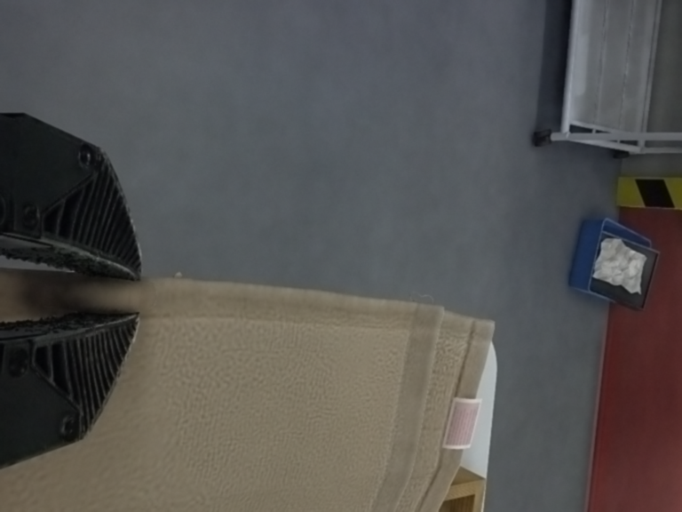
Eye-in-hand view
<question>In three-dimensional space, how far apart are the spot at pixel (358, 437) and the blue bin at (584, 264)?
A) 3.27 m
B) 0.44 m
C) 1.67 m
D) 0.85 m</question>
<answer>C</answer>
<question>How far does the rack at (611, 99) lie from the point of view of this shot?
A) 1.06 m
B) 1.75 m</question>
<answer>B</answer>
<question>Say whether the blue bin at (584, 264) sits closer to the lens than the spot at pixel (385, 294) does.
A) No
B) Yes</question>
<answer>A</answer>
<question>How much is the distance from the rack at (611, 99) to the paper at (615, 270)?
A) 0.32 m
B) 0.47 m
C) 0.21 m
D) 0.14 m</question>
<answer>B</answer>
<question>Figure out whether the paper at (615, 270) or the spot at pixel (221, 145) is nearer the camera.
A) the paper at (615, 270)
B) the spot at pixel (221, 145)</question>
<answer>B</answer>
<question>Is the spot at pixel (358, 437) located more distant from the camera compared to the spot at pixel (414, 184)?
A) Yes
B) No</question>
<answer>B</answer>
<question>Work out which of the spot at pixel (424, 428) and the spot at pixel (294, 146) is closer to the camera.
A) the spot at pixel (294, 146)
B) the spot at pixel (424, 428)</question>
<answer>B</answer>
